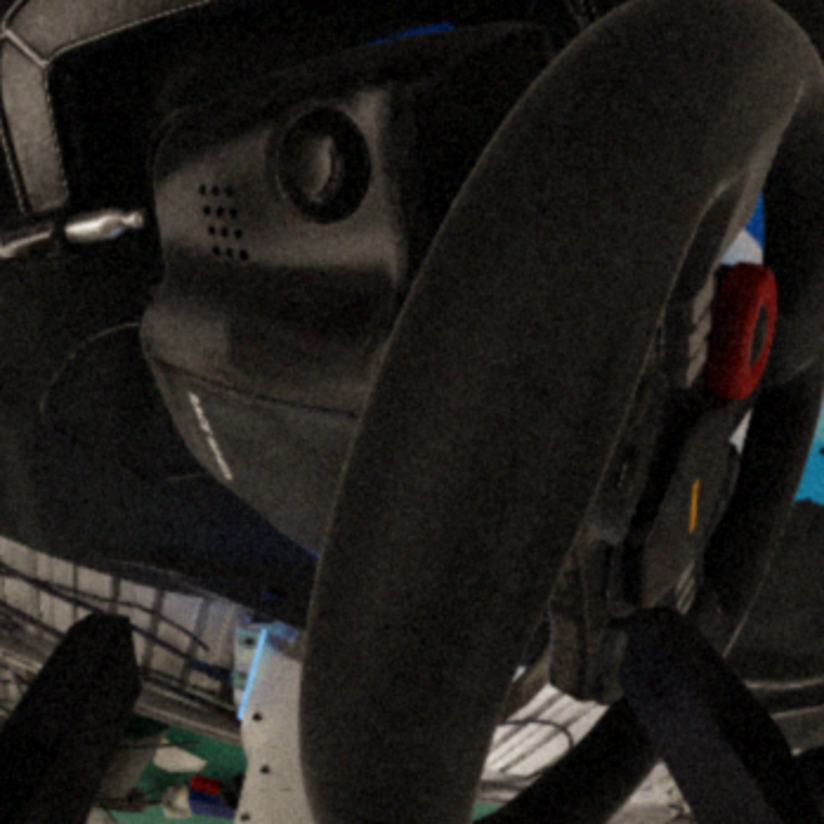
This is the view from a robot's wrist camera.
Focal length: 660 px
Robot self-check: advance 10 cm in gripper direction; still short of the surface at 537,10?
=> Yes
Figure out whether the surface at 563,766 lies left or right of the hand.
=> Right
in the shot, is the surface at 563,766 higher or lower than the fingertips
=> Lower
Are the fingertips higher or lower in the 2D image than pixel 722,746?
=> Higher
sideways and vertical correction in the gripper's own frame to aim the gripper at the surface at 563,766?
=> Right: 7.3 cm and down: 11.3 cm
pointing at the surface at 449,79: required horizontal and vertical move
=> Right: 2.3 cm and up: 11.5 cm
